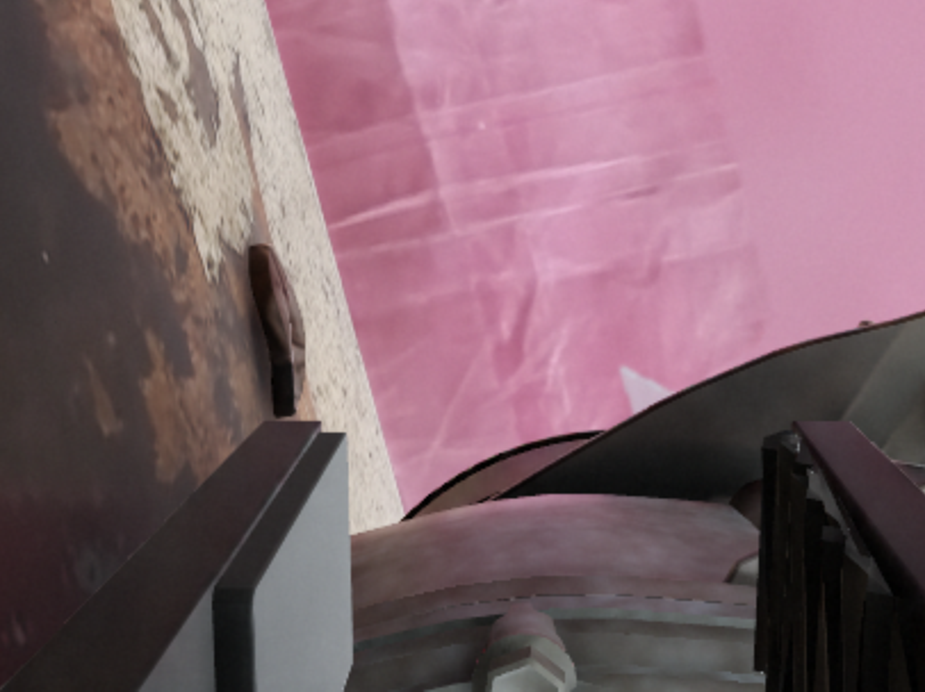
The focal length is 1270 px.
How much more forward travel do the fingers need to be level with pixel <285, 365>? Roughly is fine. Answer in a sentence.
Pixel <285, 365> lies ahead of the gripper tips, along the gripper axis, by 12 in.
does pixel <732, 629> fall within 2 in of gripper tips
True or false?
False
Where is pixel <210, 80> relative to my fingertips, in my own frame? Roughly is fine. Answer in a sentence.
From the current fingertip position, pixel <210, 80> is reached by moving 5 in to the left, 2 in up and 14 in forward.
What direction, left or right, puts the gripper in line with pixel <285, 365>? Answer in a sentence.
With respect to the fingers, pixel <285, 365> is located on the left.
